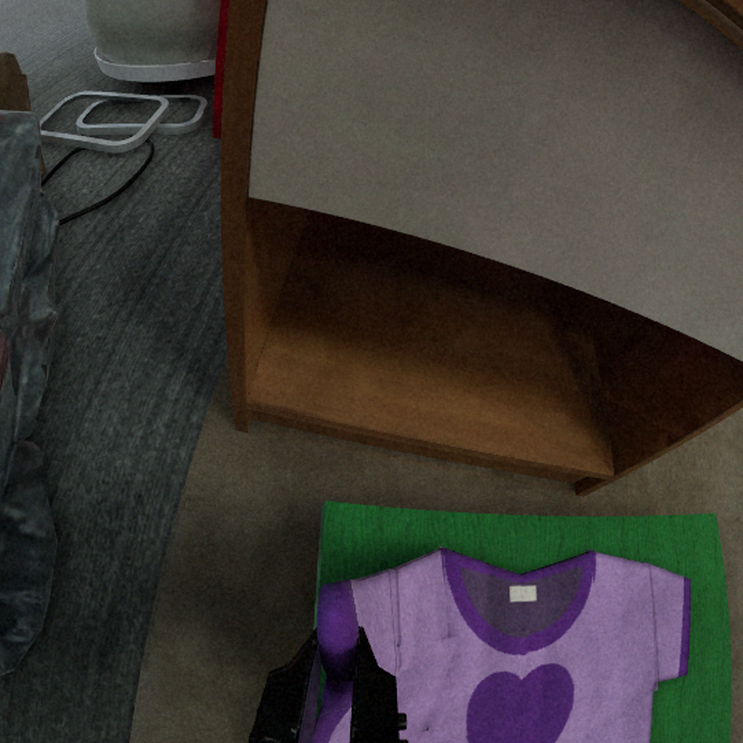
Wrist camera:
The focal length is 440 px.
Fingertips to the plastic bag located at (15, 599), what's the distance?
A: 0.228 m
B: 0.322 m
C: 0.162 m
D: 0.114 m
B
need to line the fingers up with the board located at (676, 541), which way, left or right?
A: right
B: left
A
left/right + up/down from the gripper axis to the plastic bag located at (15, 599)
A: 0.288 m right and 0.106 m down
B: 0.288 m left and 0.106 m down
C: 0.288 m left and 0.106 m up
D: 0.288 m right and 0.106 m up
B
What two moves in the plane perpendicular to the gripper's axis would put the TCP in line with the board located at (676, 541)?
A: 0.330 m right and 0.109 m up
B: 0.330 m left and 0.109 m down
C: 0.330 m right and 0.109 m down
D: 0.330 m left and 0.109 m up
C
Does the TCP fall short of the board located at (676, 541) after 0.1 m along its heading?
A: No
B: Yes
B
